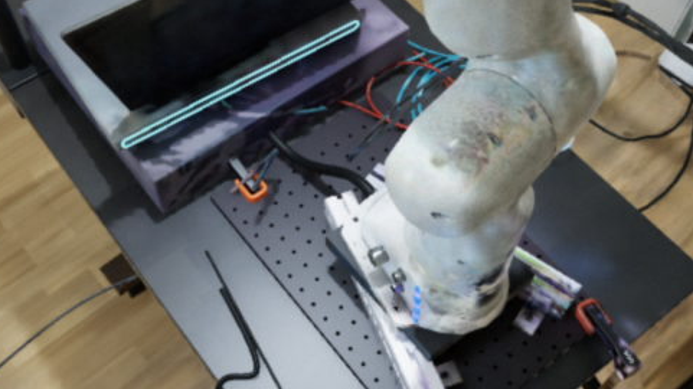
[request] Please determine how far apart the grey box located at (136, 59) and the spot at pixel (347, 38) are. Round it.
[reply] 34 centimeters.
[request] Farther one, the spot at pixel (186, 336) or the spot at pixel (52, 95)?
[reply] The spot at pixel (52, 95).
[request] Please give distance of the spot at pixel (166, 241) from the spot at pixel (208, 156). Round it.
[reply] 13 centimeters.
